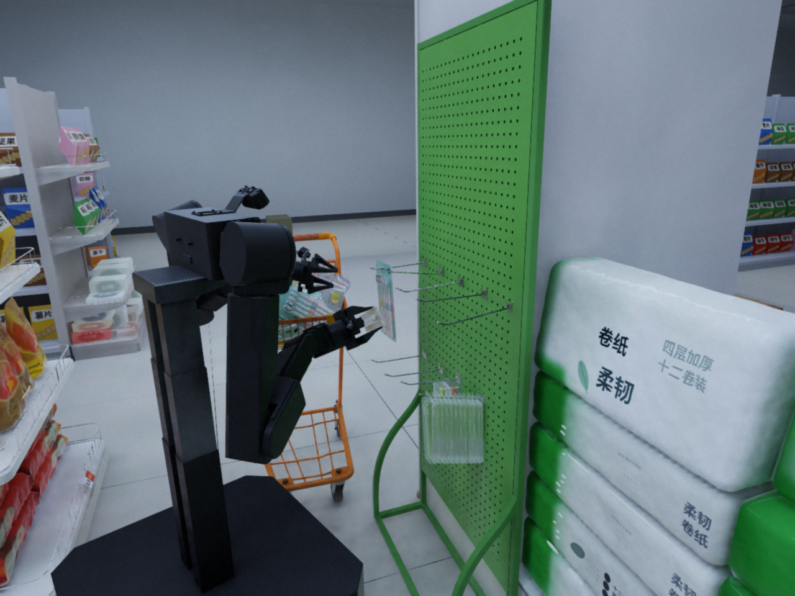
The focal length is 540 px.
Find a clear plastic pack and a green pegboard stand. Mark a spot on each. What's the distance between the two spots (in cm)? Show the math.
Clear plastic pack: at (428, 421), depth ~ 130.6 cm
Green pegboard stand: at (446, 46), depth ~ 133.4 cm
Offset across the image ~ 92.8 cm
Depth offset = 133.4 - 130.6 = 2.8 cm
Total distance = sqrt(offset across the image**2 + depth offset**2) = sqrt(92.8**2 + 2.8**2) = 92.8 cm
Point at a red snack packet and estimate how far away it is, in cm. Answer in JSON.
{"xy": [43, 481], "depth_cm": 190.6}
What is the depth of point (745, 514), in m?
0.752
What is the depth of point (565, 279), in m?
1.116
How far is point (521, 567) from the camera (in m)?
1.384
